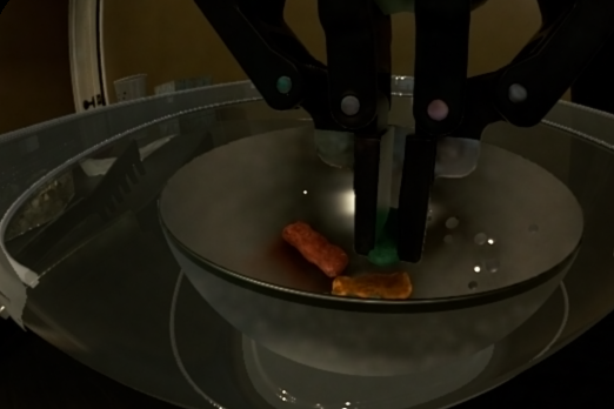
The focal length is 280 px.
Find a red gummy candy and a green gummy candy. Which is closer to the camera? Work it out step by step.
Red gummy candy: at (308, 247), depth ≈ 11.3 cm
Green gummy candy: at (379, 254), depth ≈ 8.0 cm
Comparison: 8.0 < 11.3
Closer: green gummy candy
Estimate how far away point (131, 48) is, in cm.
73.7
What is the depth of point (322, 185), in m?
0.139
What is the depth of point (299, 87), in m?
0.064
